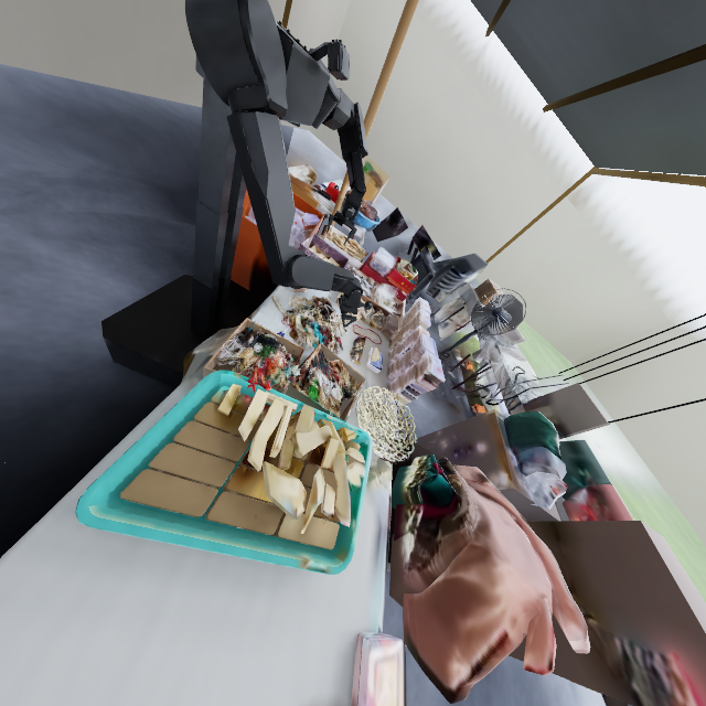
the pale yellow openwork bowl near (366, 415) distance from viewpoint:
0.804 m
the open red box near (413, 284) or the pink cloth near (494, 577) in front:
The pink cloth
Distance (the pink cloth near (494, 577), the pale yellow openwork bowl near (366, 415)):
0.559 m
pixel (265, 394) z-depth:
0.543 m
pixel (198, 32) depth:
0.326 m
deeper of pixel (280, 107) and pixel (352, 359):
Pixel (352, 359)
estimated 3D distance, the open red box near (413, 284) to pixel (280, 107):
1.040 m
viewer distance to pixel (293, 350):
0.769 m
